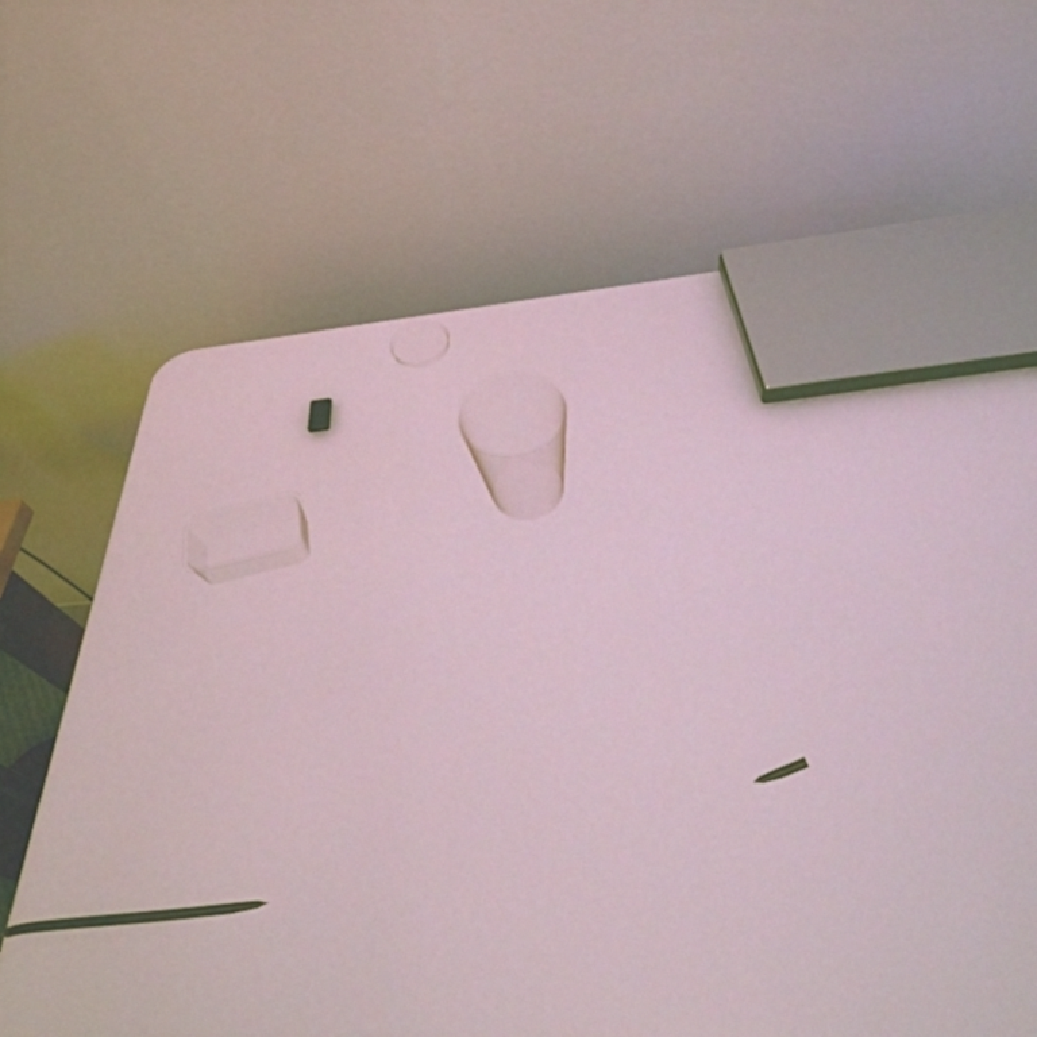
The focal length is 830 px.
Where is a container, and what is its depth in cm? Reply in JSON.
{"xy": [207, 543], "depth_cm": 65.5}
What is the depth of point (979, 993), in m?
0.426
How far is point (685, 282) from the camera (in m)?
0.759
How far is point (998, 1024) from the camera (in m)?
0.417
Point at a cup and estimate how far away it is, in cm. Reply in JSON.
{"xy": [498, 435], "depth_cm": 63.1}
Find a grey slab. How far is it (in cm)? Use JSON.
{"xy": [806, 304], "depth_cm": 69.2}
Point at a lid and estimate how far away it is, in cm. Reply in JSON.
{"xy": [420, 350], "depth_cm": 75.2}
